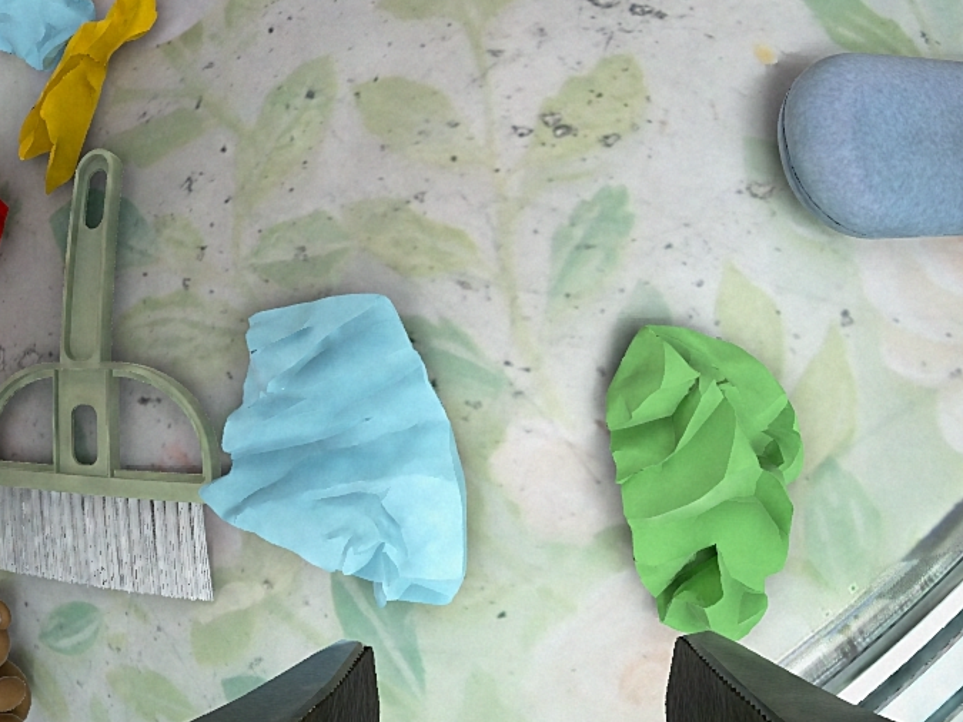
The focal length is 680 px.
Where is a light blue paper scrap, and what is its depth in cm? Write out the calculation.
Location: (320, 417)
Endpoints: (332, 297), (332, 571)
Apparent size = 571 - 297 = 274 px
Actual size ≈ 7.7 cm
Distance = focal length × actual size / apparent size = 680 × 7.7 / 274 = 19.1 cm
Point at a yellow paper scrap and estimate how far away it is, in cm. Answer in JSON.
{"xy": [73, 82], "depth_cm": 20.3}
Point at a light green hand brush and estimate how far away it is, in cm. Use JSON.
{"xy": [83, 288], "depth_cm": 20.6}
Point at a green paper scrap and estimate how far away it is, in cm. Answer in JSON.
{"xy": [729, 527], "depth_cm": 19.7}
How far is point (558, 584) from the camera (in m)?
0.204
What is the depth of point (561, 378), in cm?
20.7
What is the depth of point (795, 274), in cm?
20.8
